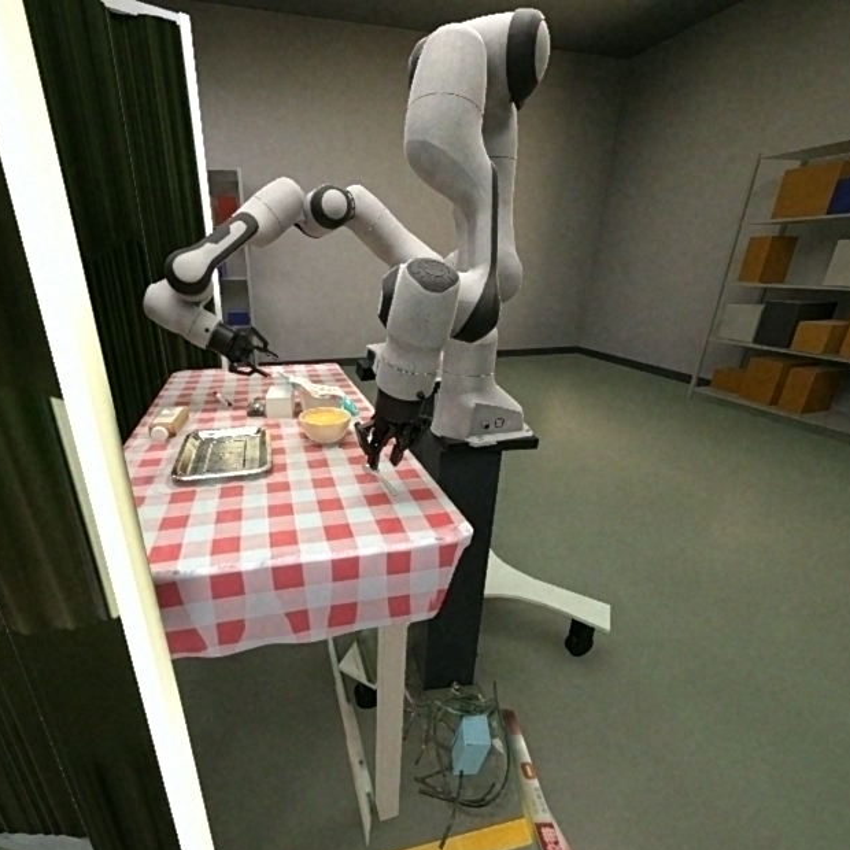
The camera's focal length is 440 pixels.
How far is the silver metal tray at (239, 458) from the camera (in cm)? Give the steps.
True size ≈ 18.4 cm
Edge pixels: (177, 456), (271, 448)
Apparent size = √((271 − 177)² + (456 − 448)²) = 94 px
Depth = focal length × true size / apparent size = 440 × 18.4 / 94 = 86.1 cm
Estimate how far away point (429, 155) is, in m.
0.620
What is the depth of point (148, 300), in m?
1.059
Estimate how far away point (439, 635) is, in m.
1.146
